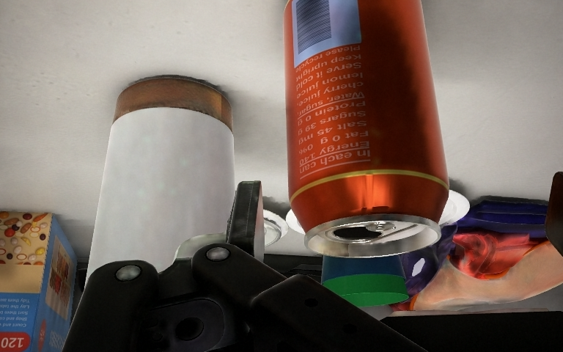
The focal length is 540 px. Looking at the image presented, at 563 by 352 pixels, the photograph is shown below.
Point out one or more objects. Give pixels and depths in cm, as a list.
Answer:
- orange-red soda can (363, 111): 20.4 cm

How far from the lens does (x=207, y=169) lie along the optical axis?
0.31m

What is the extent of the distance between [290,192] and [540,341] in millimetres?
134

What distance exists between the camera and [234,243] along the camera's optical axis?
0.13 m

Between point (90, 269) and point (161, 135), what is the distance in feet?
0.27

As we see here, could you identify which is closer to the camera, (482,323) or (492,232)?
(482,323)

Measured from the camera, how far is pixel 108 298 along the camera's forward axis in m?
0.10

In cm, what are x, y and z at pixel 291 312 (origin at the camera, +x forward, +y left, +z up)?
(9.2, -0.2, -2.3)

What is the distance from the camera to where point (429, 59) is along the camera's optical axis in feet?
0.76

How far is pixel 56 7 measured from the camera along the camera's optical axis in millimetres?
266

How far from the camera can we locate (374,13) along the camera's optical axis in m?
0.22

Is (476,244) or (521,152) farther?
(476,244)

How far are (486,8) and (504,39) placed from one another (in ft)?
0.11

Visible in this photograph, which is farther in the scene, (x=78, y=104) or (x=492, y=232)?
(x=492, y=232)

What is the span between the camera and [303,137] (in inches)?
8.45

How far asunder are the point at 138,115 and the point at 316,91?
0.14 metres

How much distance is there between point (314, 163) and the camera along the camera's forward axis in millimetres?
206

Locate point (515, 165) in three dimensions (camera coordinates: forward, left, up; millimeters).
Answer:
(463, -200, 9)
